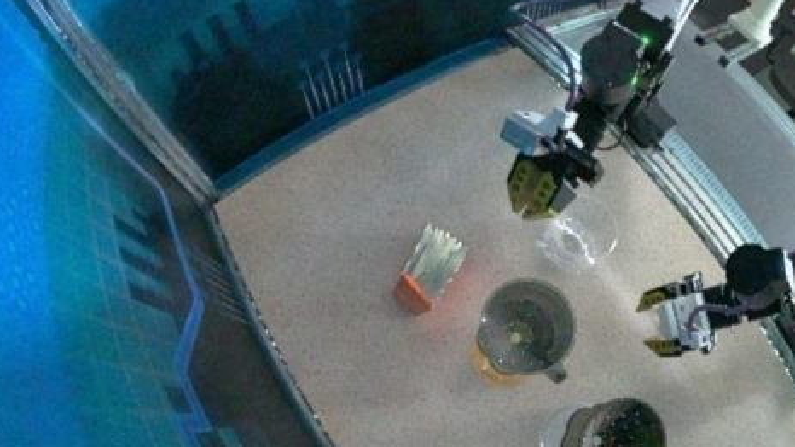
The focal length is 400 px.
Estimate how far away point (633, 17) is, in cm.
36.0
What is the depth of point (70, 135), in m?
0.264
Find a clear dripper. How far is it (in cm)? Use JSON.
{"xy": [596, 231], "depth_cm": 58.3}
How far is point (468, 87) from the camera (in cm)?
73.5
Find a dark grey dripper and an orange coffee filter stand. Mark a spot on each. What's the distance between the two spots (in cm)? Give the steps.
Dark grey dripper: at (545, 331), depth ≈ 45.8 cm
Orange coffee filter stand: at (422, 301), depth ≈ 47.1 cm
Gap in the image plane ≈ 14.8 cm
Depth gap = 47.1 - 45.8 = 1.3 cm
Straight-line distance = √(gap in the image plane² + depth gap²) = √(14.8² + 1.3²) = 14.9 cm
